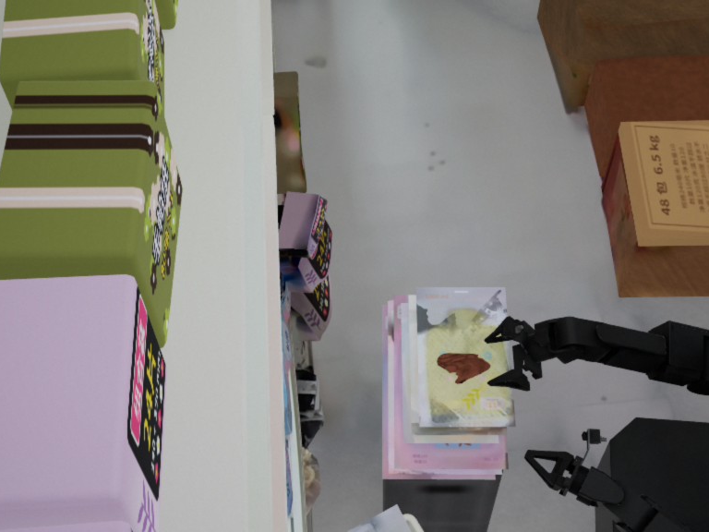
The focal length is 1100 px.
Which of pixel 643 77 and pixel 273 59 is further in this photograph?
pixel 643 77

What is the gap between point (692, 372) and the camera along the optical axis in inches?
83.22

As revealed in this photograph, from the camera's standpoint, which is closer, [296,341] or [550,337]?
[550,337]

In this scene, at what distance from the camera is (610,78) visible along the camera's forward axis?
3093 mm

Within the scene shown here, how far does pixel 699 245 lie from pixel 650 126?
0.364m

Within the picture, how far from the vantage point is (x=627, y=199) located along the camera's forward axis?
284.0 centimetres

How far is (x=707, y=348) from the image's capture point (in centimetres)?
214.4

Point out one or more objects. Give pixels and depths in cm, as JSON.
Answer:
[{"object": "cardboard box", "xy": [707, 209], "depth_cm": 274.8}, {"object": "cream packet", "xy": [414, 349], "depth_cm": 229.5}, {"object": "thin flat package", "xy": [466, 439], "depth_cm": 220.1}, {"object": "thin pink package", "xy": [385, 356], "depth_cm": 237.5}]

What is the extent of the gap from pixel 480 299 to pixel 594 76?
110.1 centimetres

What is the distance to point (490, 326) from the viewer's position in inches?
90.74

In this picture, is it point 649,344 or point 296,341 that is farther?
point 296,341

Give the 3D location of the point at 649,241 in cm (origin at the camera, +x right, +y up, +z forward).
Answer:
(73.3, 6.1, 271.5)

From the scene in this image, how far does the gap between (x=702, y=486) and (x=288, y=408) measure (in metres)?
0.992

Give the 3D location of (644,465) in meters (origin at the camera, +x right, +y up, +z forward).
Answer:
(0.645, -0.444, 2.428)

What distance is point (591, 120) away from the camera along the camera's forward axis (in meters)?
3.223

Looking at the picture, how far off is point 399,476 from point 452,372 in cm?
23.6

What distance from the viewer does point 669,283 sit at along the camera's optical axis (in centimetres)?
288.4

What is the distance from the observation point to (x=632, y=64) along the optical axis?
3119 mm
